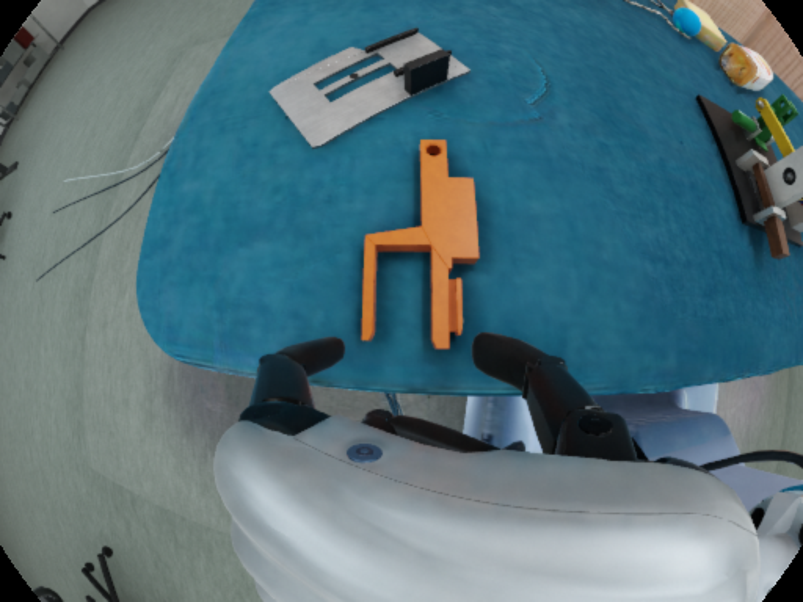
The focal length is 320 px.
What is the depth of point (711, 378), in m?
0.16
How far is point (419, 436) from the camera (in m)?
0.10
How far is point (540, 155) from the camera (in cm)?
19.4
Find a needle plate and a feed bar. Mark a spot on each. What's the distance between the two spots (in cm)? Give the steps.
Needle plate: at (417, 63), depth ≈ 17.5 cm
Feed bar: at (457, 201), depth ≈ 17.5 cm
Offset across the image ≈ 10.4 cm
Depth offset = 17.5 − 17.5 = 0.0 cm
Total distance = √(offset across the image² + depth offset²) = √(10.4² + 0.0²) = 10.4 cm
